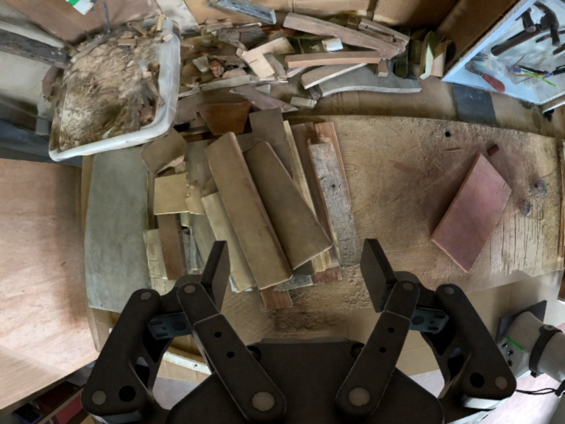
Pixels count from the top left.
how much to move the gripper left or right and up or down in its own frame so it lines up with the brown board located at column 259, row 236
4.3 cm left, 12.7 cm down.
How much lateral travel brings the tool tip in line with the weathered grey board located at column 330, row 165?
7.9 cm right.
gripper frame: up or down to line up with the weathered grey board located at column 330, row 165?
Down.
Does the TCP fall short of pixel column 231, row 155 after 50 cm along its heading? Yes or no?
No.
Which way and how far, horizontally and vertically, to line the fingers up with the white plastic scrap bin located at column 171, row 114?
20.9 cm left, 5.4 cm up.
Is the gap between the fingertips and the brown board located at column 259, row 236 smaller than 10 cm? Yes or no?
No.
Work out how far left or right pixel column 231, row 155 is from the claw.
8.8 cm left.
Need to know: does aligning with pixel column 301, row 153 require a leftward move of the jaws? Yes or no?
No.
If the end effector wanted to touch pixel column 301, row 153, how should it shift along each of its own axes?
2.9 cm right, 3.6 cm down, 37.0 cm forward.
